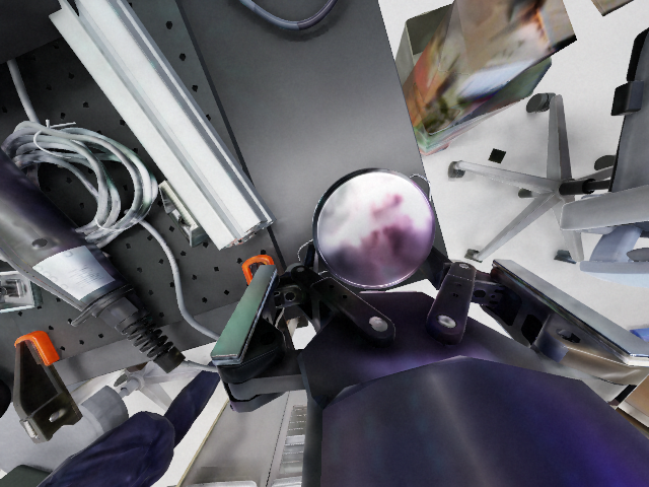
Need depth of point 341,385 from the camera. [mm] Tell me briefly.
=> Close to 57 mm.
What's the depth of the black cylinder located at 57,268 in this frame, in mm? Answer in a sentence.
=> I'd estimate 150 mm.
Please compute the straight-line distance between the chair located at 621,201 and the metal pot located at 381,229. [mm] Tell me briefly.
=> Best guess: 536 mm.
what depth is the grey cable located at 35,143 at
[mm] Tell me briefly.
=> Around 144 mm.
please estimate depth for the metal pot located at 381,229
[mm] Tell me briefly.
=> Estimated at 128 mm.
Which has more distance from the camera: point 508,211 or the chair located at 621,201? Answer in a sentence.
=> The more distant is point 508,211.
